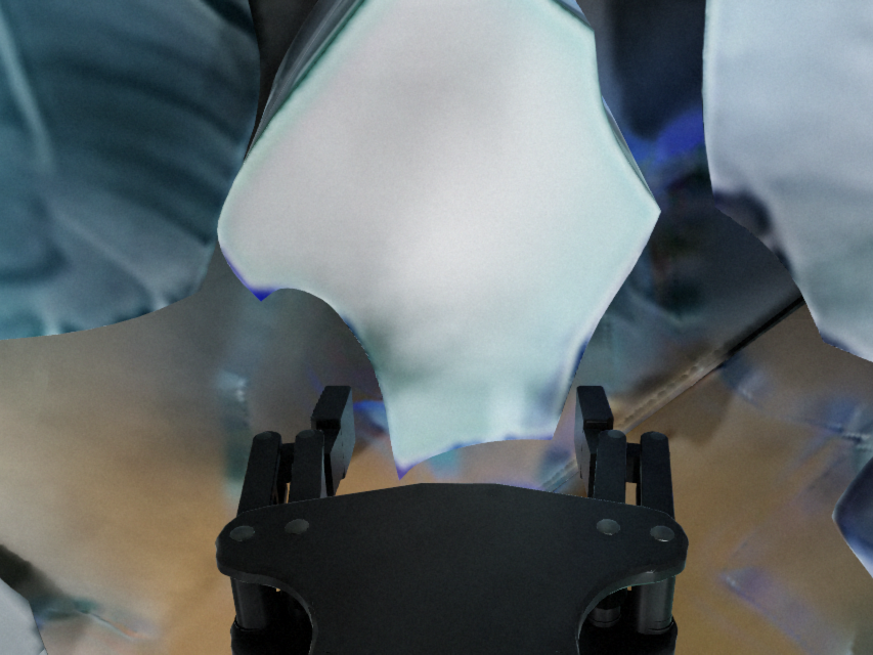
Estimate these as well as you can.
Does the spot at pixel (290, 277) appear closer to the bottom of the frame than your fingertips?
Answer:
No.
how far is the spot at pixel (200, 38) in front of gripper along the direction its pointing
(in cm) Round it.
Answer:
The remaining forward travel before the fingers are even with the spot at pixel (200, 38) is 3 centimeters.
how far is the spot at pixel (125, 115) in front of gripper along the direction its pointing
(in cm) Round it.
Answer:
The remaining forward travel before the fingers are even with the spot at pixel (125, 115) is 2 centimeters.
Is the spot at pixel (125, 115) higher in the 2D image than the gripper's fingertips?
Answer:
Yes.
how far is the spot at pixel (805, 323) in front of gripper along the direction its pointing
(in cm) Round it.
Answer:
The remaining forward travel before the fingers are even with the spot at pixel (805, 323) is 8 centimeters.
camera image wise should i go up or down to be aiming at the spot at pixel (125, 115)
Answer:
To point straight at the spot at pixel (125, 115), the robot's hand shifts in its camera picture up.
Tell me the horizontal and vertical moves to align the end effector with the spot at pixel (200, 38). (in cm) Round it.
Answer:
For a straight-on approach to the spot at pixel (200, 38), shift the end effector 7 centimeters to the left and 10 centimeters up.
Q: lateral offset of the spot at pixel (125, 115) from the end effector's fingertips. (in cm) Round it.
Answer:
The horizontal offset in the image from the tool tip to the spot at pixel (125, 115) is 9 centimeters to the left.
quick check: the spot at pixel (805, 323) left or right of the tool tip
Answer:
With the gripper as reference, the spot at pixel (805, 323) sits to the right.
